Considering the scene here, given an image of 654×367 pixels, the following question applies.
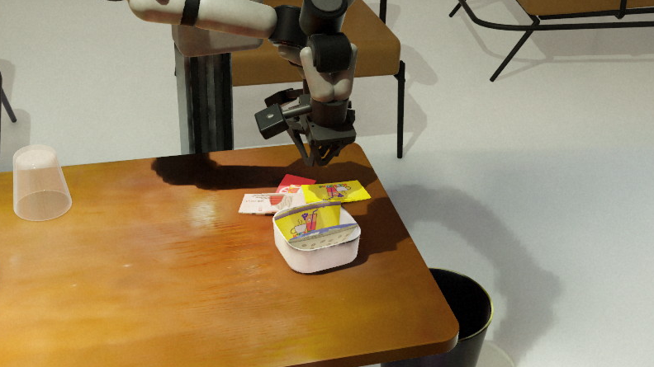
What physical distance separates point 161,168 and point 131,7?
1.288ft

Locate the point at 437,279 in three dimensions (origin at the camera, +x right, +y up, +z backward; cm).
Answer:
(25.0, -21.9, -203.5)

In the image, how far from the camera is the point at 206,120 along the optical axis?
1975mm

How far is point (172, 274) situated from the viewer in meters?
1.432

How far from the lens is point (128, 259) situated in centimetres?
146.1

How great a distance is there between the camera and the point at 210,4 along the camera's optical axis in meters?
1.394

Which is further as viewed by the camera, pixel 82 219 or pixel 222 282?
pixel 82 219

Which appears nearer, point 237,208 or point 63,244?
point 63,244

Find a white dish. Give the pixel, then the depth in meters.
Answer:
(320,261), 1.433 meters

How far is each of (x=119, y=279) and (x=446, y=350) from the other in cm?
51.8

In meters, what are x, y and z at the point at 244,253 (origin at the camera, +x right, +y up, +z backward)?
(-0.134, -0.115, -1.483)

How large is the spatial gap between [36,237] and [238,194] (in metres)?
0.350

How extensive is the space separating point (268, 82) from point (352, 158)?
0.966m

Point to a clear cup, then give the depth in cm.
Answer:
[30,190], 151.5 cm

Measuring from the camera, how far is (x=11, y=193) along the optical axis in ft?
5.276

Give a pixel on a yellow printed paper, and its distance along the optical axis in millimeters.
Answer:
(353,188), 1648 millimeters

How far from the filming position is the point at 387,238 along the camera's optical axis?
153.1cm

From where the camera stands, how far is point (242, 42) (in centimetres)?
176.2

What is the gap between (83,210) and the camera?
157.1cm
